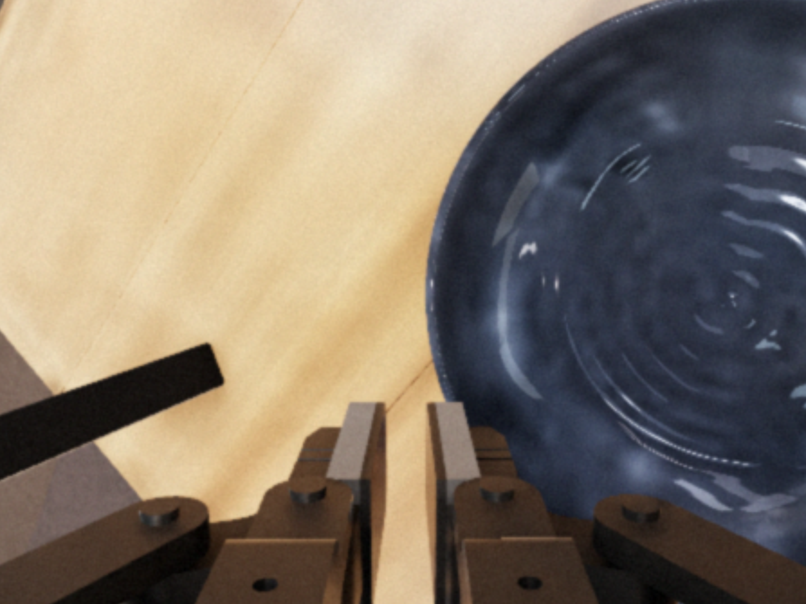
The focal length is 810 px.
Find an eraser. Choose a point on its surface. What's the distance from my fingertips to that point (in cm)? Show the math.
Where the fingertips would meet: at (406, 465), depth ≈ 14.9 cm
Eraser: at (114, 406), depth ≈ 35.1 cm
Forward = object depth - fingertip depth = 35.1 - 14.9 = 20.2 cm
Right of the fingertips ≈ -13.5 cm
Down from the fingertips ≈ 1.5 cm
Total distance = √(forward² + right² + down²) = √(20.2² + (-13.5)² + 1.5²) = 24.3 cm
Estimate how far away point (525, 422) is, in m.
0.309
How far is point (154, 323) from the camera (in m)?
0.426
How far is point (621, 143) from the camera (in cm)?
29.2
